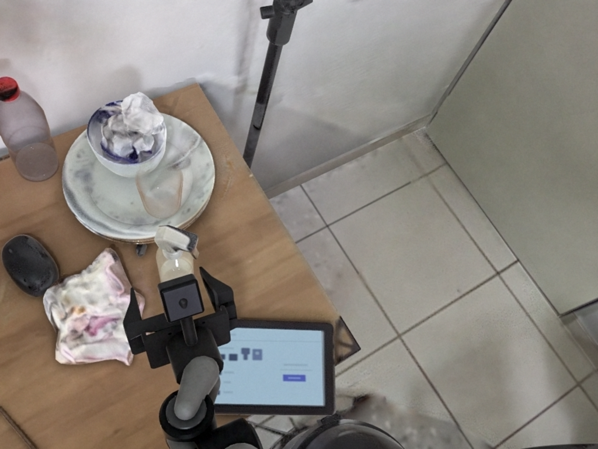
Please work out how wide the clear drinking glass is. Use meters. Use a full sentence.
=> Side to side, the width of the clear drinking glass is about 0.066 m.
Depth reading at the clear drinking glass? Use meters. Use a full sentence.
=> The distance between the camera and the clear drinking glass comes out to 0.928 m.
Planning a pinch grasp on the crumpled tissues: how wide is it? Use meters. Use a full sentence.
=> The width across the crumpled tissues works out to 0.103 m.
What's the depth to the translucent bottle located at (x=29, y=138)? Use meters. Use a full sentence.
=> As far as I can tell, the translucent bottle located at (x=29, y=138) is 0.810 m from the camera.
